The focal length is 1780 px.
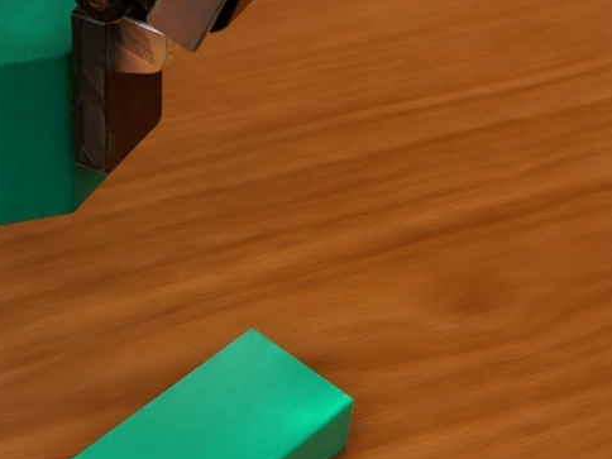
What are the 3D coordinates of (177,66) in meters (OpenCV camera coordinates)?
(-0.033, -0.042, 0.458)

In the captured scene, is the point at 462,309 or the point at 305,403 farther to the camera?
the point at 462,309

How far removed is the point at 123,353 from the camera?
37.9 cm

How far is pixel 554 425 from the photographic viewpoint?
37.4 cm

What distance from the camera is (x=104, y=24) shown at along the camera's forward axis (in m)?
0.318

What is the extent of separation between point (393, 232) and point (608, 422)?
0.071 metres

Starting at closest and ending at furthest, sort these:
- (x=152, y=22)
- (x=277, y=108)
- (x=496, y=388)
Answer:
(x=152, y=22) < (x=496, y=388) < (x=277, y=108)

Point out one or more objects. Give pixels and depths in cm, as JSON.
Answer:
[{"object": "green block", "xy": [232, 444], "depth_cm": 34.2}]

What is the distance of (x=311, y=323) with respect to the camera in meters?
0.391

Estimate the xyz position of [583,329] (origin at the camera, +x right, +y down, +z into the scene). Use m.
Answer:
(0.062, 0.022, 0.396)

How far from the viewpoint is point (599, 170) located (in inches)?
17.31

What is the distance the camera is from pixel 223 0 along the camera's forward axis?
11.55 inches

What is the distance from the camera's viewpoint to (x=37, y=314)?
0.386m

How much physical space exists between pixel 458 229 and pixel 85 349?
9.5cm

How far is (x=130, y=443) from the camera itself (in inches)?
13.38

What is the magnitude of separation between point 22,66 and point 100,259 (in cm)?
8.3

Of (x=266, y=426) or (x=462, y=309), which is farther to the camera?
(x=462, y=309)

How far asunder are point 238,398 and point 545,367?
2.94 inches
